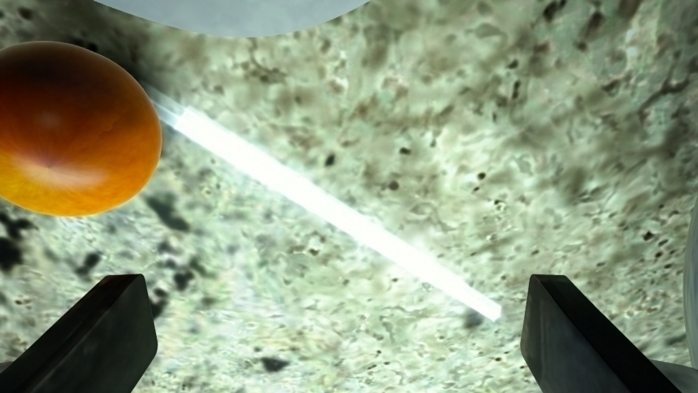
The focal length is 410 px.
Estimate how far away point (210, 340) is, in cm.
25.2
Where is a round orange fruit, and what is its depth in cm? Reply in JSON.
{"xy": [108, 121], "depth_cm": 13.3}
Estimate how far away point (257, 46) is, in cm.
16.2
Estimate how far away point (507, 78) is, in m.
0.17
